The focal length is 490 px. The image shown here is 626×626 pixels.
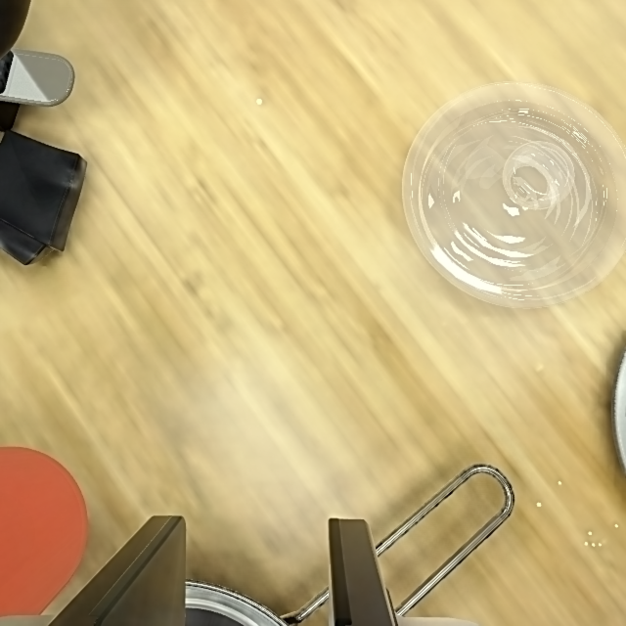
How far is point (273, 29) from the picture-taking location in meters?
0.21

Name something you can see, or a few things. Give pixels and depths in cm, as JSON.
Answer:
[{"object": "silver pan", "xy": [412, 521], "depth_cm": 16.4}, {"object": "clear lid", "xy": [518, 150], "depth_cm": 17.4}]

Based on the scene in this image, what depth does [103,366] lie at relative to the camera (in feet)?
0.63

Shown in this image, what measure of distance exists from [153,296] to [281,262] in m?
0.05

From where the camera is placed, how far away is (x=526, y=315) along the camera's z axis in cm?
19.6

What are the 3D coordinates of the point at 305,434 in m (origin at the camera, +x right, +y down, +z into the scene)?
(-0.003, 0.047, 0.189)

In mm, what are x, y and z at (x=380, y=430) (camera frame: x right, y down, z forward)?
(26, 46, 189)

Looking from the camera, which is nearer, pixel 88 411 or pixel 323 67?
pixel 88 411

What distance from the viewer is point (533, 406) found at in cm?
19.1

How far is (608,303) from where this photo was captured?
19.7 cm

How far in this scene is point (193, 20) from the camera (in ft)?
0.70

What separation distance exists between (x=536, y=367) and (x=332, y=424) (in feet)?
0.28

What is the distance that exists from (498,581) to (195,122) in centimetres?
21.8

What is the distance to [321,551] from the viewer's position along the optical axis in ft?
0.60

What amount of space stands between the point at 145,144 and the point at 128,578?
0.18 m

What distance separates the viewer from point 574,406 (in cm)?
19.1
